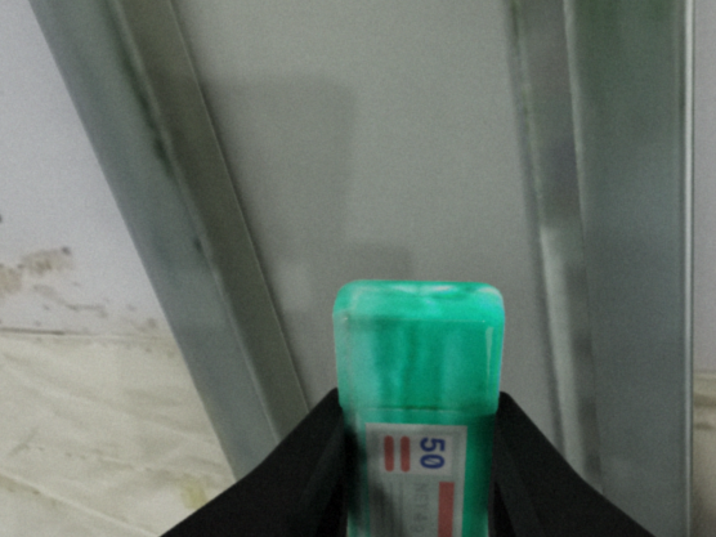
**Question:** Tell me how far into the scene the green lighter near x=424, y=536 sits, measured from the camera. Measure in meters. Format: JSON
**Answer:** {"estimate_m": 0.115}

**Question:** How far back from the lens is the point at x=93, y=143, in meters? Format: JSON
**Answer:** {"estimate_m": 0.156}

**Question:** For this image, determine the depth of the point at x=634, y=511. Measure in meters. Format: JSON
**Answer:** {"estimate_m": 0.160}

